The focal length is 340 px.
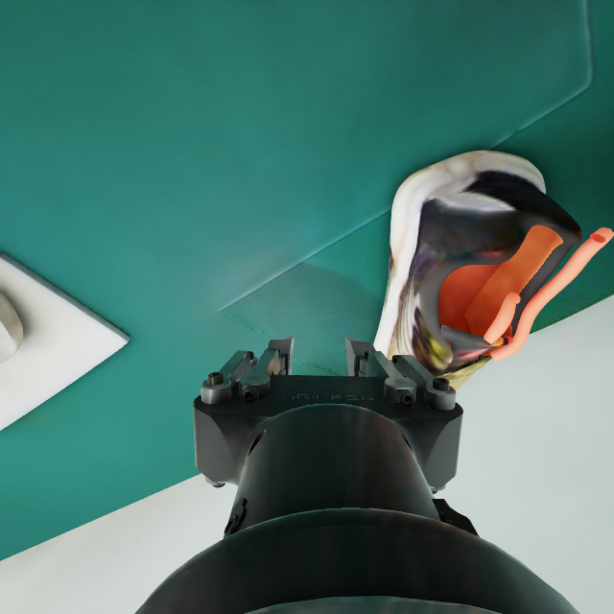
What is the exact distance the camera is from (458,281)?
30.6 cm

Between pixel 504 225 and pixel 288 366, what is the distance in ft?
0.529

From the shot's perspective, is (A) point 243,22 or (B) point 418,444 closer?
(B) point 418,444

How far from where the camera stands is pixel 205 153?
0.250 m

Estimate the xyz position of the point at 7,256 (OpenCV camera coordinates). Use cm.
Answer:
(-24.5, -4.1, 28.2)

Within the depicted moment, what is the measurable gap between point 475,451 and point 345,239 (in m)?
0.392

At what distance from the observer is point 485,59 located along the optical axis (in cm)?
23.2

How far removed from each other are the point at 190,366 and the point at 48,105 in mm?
257

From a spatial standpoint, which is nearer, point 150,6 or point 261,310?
point 150,6

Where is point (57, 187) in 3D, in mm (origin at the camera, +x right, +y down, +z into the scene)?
(-184, -88, 254)

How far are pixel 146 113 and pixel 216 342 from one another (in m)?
0.214

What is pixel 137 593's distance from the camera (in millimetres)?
636

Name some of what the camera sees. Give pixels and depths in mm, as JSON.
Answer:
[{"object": "multicoloured trainer", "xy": [468, 286], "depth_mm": 311}]

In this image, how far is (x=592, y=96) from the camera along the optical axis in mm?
253

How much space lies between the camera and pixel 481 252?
221 mm

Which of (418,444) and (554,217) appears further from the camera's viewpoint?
(554,217)

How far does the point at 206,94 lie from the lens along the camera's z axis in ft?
0.748

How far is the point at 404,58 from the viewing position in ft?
0.744
